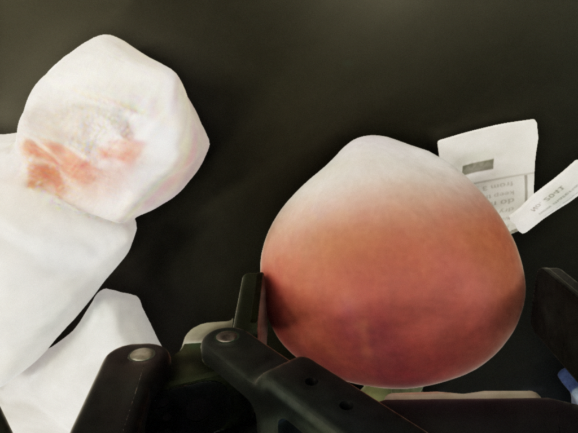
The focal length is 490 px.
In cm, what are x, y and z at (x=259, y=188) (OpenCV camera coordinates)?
(-1.1, -1.1, 18.8)

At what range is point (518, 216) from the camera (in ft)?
0.532

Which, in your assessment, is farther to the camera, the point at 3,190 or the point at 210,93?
the point at 210,93

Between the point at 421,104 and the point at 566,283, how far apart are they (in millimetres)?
73

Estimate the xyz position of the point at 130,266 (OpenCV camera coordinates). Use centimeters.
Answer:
(-6.7, 2.1, 20.7)

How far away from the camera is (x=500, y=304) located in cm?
13.7

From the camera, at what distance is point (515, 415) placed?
0.291 feet

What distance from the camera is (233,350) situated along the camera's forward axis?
0.108 meters

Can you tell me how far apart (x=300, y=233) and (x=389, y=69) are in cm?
6.5

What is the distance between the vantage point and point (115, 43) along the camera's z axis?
0.457 feet

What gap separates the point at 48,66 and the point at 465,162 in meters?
0.148

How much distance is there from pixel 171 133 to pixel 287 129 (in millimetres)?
53

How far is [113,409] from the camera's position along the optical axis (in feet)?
0.298

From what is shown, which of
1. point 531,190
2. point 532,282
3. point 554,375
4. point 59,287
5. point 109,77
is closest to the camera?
point 109,77

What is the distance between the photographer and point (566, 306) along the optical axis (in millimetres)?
138

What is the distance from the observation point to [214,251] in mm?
203

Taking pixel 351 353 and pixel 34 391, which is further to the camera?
pixel 34 391

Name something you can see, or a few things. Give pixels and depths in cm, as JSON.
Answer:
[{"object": "plush turnip", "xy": [402, 238], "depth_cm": 13.6}]
